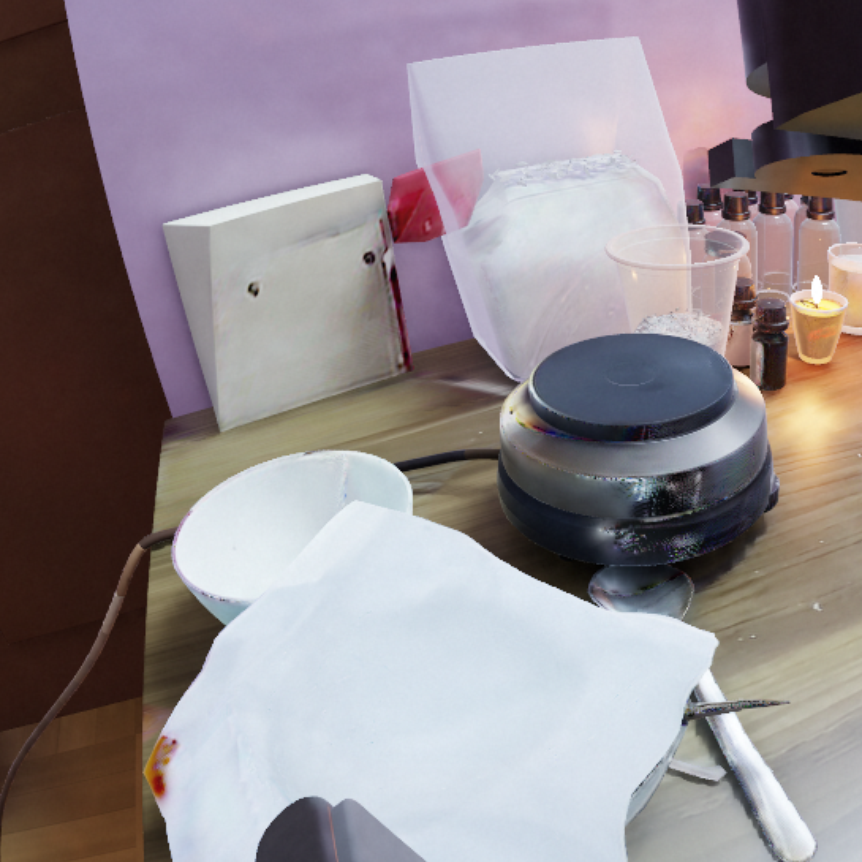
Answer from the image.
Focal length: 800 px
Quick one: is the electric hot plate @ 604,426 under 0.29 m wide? yes
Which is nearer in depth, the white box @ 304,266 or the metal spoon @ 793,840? the metal spoon
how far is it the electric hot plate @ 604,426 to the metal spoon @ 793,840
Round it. about 0.19 m
